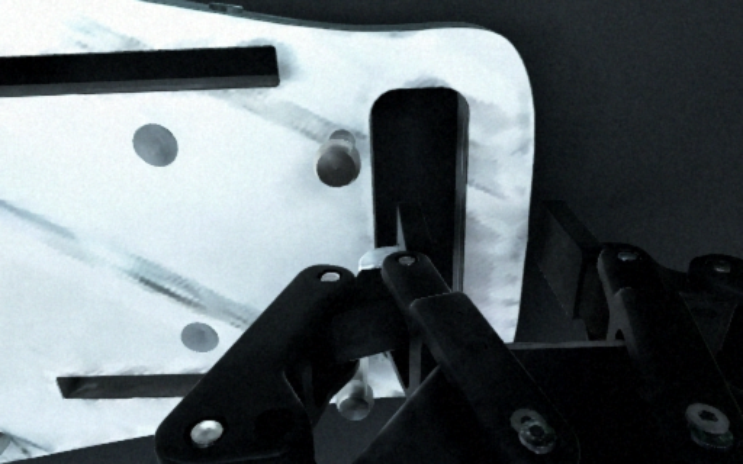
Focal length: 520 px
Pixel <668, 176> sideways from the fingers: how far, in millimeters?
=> The off-center distance of pixel <668, 176> from the gripper centerline is 67 millimeters to the right.
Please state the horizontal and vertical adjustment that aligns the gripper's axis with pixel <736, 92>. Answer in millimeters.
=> In the gripper's own frame, pointing the fingers straight at pixel <736, 92> calls for a shift of 82 millimeters to the right and 40 millimeters up.
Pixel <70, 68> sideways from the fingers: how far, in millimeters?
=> The off-center distance of pixel <70, 68> from the gripper centerline is 130 millimeters to the left.
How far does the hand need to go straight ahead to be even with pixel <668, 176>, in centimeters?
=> In the pointing direction, the distance still to close between the jaws and pixel <668, 176> is 1.3 centimeters.
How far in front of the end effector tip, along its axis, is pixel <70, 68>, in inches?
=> The fingertips would draw even with pixel <70, 68> after a forward move of 0.7 inches.
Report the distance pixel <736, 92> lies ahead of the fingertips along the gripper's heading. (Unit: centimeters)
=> In the pointing direction, the distance still to close between the jaws and pixel <736, 92> is 1.3 centimeters.
